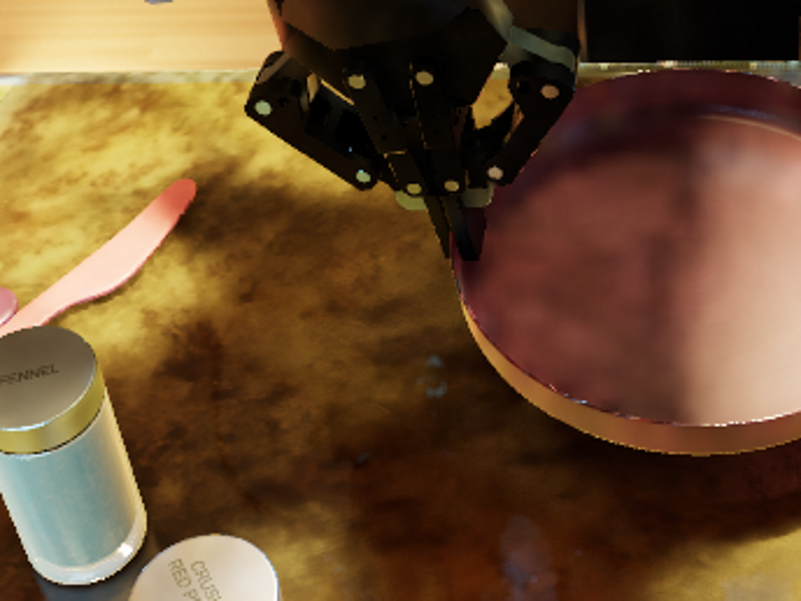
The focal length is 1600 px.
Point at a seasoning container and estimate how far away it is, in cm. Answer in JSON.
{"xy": [91, 481], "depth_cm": 53.6}
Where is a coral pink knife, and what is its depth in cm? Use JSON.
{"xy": [159, 217], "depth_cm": 69.5}
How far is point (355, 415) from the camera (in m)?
0.621
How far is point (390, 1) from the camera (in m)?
0.526
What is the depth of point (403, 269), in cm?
67.7
